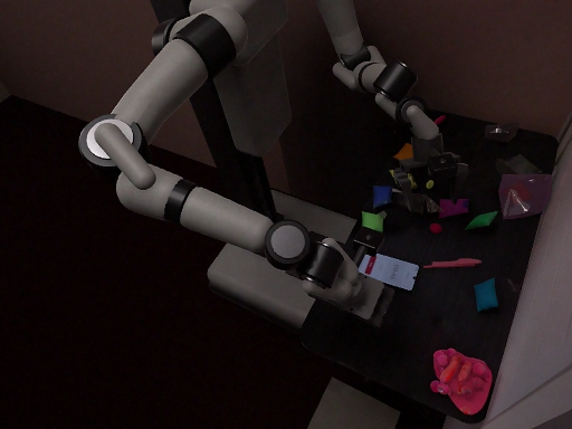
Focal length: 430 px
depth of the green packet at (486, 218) ~93.4 cm.
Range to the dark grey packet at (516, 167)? ~106.1 cm.
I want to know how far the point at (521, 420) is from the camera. ~52.4 cm.
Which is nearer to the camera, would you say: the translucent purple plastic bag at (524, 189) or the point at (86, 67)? The translucent purple plastic bag at (524, 189).
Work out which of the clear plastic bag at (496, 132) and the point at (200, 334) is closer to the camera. The clear plastic bag at (496, 132).
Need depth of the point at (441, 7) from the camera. ~102.0 cm.
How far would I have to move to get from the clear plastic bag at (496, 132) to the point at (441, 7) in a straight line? ~34.6 cm.
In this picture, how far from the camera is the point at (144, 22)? ~162.2 cm.
